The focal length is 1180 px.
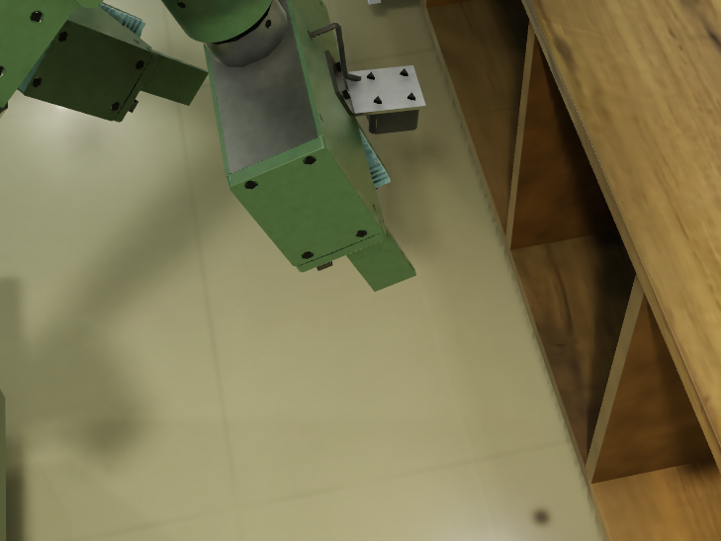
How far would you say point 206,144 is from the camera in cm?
151.0

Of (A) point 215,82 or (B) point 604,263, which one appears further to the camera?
(B) point 604,263

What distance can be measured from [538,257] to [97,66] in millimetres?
722

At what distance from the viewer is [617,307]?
1.196 metres

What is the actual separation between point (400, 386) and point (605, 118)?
47.8 centimetres

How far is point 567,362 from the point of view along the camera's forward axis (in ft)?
3.804

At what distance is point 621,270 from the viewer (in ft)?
4.012

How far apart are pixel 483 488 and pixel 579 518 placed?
10.1 cm

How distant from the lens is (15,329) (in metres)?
1.352

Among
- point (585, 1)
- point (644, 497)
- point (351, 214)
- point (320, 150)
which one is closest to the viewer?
point (320, 150)

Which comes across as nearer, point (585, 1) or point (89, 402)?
point (585, 1)

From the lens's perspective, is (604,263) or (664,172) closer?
(664,172)

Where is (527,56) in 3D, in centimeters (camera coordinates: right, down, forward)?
(14.7, -18.8, 103.3)

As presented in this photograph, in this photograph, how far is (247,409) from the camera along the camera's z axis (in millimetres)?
1281

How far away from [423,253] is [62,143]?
1.612 ft

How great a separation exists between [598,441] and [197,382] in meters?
0.475

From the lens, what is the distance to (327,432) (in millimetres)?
1262

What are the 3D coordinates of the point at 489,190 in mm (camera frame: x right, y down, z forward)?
(141, -88, 1294)

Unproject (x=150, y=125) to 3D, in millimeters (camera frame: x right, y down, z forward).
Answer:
(-271, -188, 1534)

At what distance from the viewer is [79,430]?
50.13 inches

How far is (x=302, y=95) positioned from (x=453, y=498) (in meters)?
0.804

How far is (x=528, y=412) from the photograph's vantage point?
1.267 meters

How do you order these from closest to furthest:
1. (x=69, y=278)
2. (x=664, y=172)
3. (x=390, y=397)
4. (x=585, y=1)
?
(x=664, y=172), (x=585, y=1), (x=390, y=397), (x=69, y=278)
